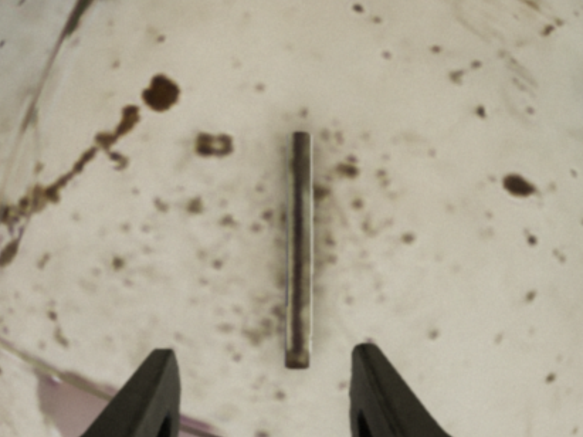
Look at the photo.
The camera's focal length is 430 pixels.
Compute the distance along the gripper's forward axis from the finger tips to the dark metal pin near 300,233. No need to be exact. 0.06 m.
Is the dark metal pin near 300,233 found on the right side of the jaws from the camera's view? Yes.
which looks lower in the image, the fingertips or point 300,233 The fingertips.
